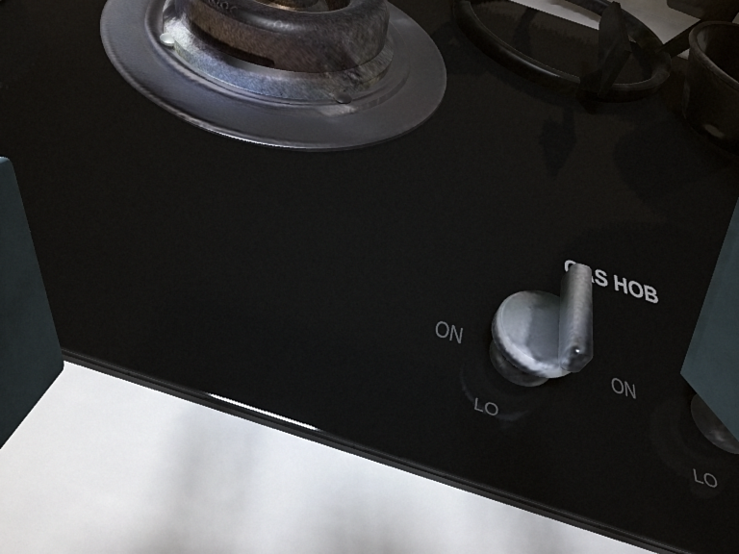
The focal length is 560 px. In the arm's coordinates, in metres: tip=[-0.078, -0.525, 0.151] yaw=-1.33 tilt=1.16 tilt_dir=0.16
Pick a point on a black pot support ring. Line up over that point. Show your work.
Black pot support ring: at (611, 37)
Spot straight below the gripper: (280, 553)
Gap right in the picture ~ 0.174 m
Gap up in the picture ~ 0.292 m
Picture right, in the arm's axes = (cos(yaw), sin(yaw)) = (cos(-1.33), sin(-1.33)) = (0.238, -0.971)
Picture up, in the arm's axes = (-sin(yaw), cos(yaw)) = (0.971, 0.238)
Move = gap right * picture right + gap up * picture up = 0.174 * (0.238, -0.971) + 0.292 * (0.971, 0.238) = (0.325, -0.099) m
Target = tip + move = (-0.078, -0.525) + (0.325, -0.099) = (0.247, -0.624) m
Length of the move = sqrt(0.325**2 + (-0.099)**2) = 0.340 m
Lined up before moving (within 0.02 m)? 0.340 >= 0.02, so no
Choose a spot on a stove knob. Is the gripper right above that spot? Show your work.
Stove knob: at (524, 337)
Spot straight below the gripper: (280, 553)
Gap right in the picture ~ 0.081 m
Gap up in the picture ~ 0.071 m
Picture right, in the arm's axes = (cos(yaw), sin(yaw)) = (cos(-1.33), sin(-1.33)) = (0.238, -0.971)
Picture up, in the arm's axes = (-sin(yaw), cos(yaw)) = (0.971, 0.238)
Move = gap right * picture right + gap up * picture up = 0.081 * (0.238, -0.971) + 0.071 * (0.971, 0.238) = (0.088, -0.062) m
Target = tip + move = (-0.078, -0.525) + (0.088, -0.062) = (0.010, -0.587) m
Length of the move = sqrt(0.088**2 + (-0.062)**2) = 0.108 m
Lined up (within 0.02 m)? 0.108 >= 0.02, so no
